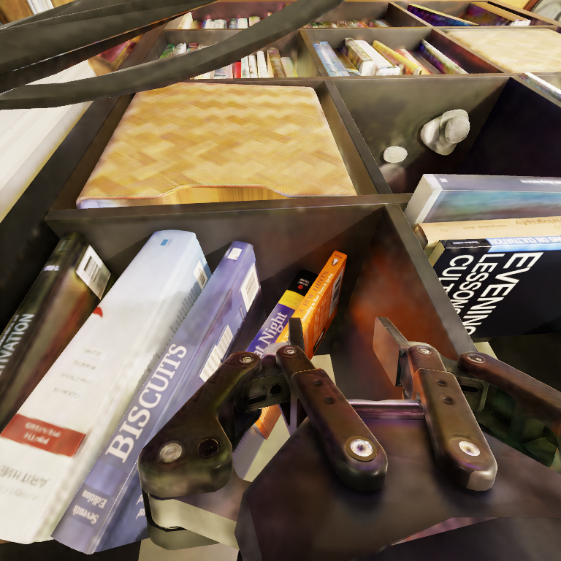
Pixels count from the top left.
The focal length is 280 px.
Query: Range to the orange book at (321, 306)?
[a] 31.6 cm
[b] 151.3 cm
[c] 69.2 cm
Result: a
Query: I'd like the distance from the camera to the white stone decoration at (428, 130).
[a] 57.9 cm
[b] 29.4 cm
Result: a
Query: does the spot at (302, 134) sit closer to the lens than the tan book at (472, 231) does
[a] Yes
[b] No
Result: b
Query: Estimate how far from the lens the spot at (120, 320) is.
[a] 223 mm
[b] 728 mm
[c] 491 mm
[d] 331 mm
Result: a
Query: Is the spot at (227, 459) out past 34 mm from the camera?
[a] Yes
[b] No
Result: a
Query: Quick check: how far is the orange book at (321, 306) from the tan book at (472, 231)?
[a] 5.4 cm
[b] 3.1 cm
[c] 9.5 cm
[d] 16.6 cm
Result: d
